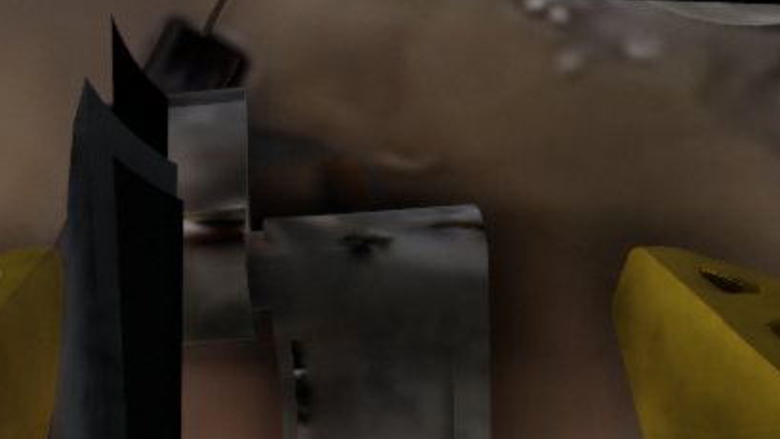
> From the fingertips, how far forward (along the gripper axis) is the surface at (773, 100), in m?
0.020
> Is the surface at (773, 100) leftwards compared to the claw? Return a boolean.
False
